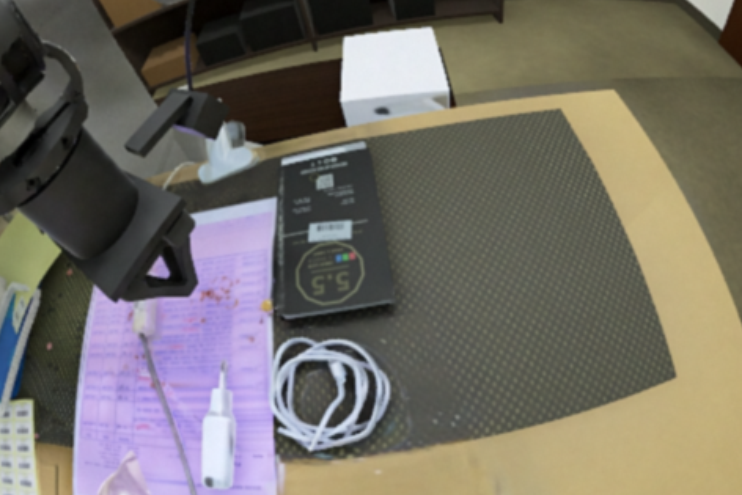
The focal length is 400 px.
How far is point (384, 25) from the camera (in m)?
1.80
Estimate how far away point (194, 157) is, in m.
0.80
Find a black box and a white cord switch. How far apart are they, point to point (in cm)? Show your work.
Black box: at (338, 274), depth ≈ 31.4 cm
White cord switch: at (145, 316), depth ≈ 32.7 cm
Gap in the image plane ≈ 18.5 cm
Depth gap = 32.7 − 31.4 = 1.3 cm
Distance = √(gap in the image plane² + depth gap²) = √(18.5² + 1.3²) = 18.5 cm
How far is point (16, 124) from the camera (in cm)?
13.0
